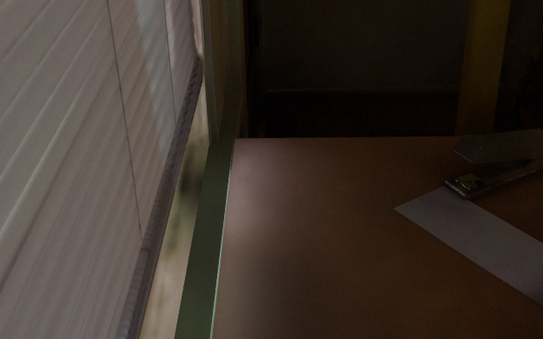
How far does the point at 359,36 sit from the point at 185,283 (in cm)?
194.8

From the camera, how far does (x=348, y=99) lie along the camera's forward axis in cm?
263.4

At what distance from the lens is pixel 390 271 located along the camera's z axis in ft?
2.413

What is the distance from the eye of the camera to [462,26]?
8.500ft

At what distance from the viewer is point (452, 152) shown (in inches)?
36.05

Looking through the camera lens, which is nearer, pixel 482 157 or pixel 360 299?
pixel 360 299

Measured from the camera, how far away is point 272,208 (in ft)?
2.716

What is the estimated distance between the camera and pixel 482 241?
76.9 cm

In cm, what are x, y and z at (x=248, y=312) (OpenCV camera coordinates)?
(-2.0, 12.8, 69.3)

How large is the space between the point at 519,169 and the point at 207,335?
0.401 meters

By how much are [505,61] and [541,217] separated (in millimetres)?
1979

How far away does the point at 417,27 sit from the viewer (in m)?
2.589

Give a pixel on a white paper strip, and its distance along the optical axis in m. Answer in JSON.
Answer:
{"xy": [479, 235], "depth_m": 0.777}

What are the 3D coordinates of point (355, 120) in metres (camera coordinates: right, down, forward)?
(0.275, -0.160, 2.509)

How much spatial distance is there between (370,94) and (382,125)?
22.3cm

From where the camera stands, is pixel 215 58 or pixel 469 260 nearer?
pixel 469 260

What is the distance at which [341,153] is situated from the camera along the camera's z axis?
920mm

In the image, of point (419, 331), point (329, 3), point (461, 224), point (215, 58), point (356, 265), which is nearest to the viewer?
point (419, 331)
